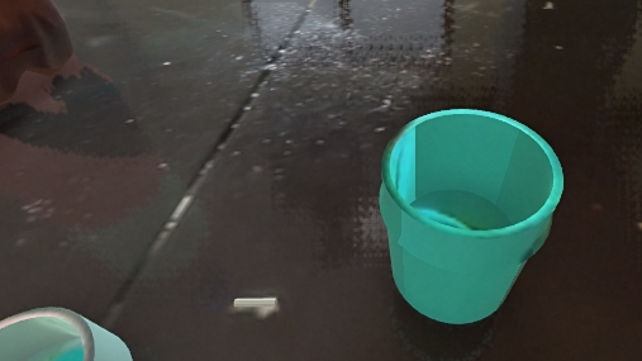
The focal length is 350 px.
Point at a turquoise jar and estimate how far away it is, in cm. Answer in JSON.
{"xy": [469, 205], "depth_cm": 9.1}
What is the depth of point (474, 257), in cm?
6.0
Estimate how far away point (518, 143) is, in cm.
7.4
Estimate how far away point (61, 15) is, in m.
0.19
